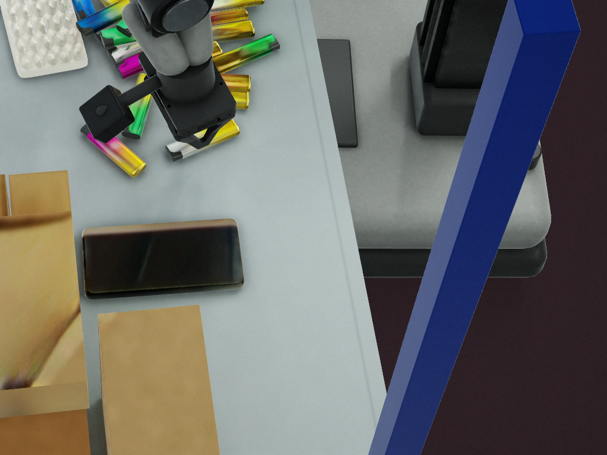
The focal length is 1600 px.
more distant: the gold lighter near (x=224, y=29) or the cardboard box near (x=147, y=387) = The gold lighter
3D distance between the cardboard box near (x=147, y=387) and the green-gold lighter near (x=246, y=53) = 0.5 meters
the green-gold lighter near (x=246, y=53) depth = 1.8 meters
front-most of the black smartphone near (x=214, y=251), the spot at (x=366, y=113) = The black smartphone near (x=214, y=251)
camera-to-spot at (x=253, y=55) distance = 1.8 meters
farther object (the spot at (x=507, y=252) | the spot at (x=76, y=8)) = The spot at (x=507, y=252)
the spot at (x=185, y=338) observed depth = 1.4 meters
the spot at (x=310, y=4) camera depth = 2.5 meters
